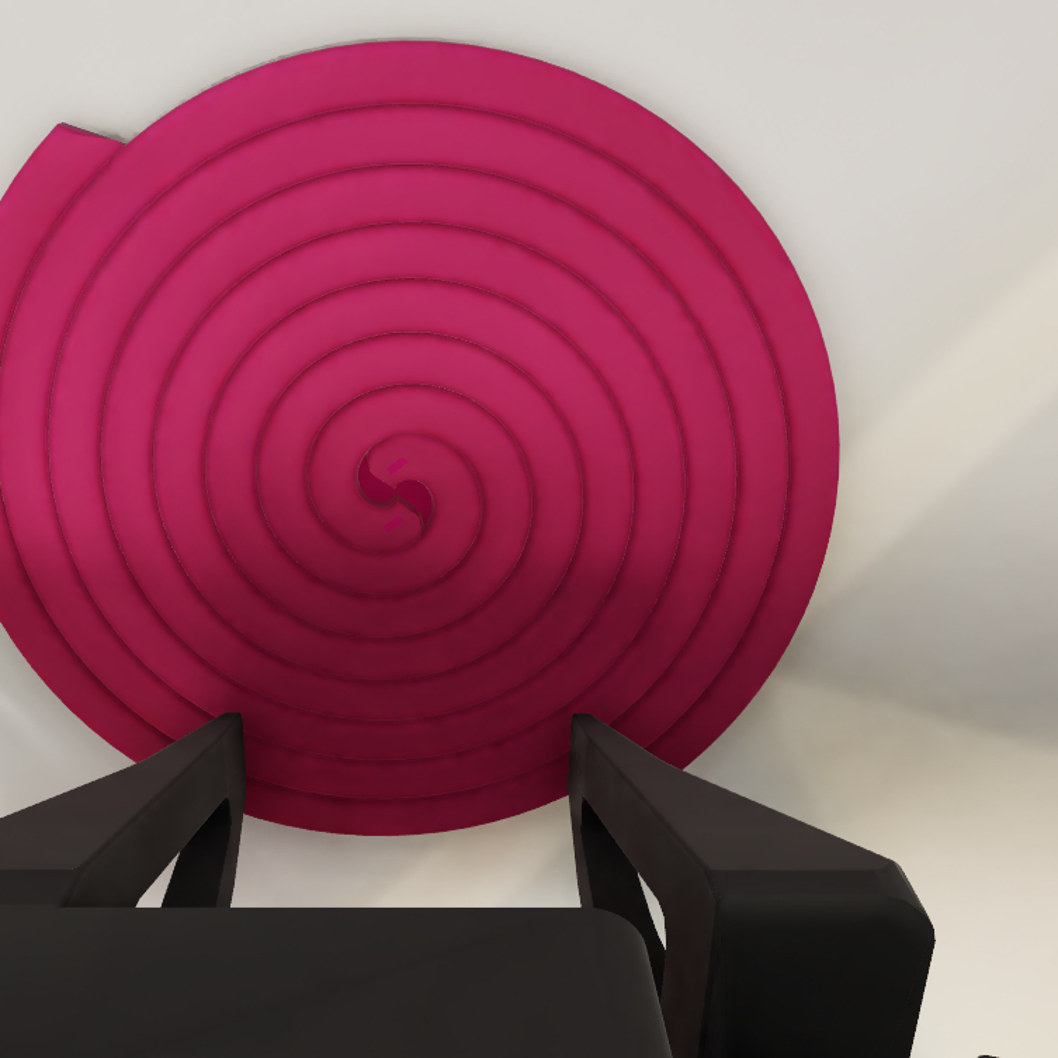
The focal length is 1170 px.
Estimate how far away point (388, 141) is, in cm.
14.9
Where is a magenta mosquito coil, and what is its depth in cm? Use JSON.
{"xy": [255, 488], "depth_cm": 16.8}
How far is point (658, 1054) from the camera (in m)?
0.090
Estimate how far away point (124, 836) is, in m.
0.120
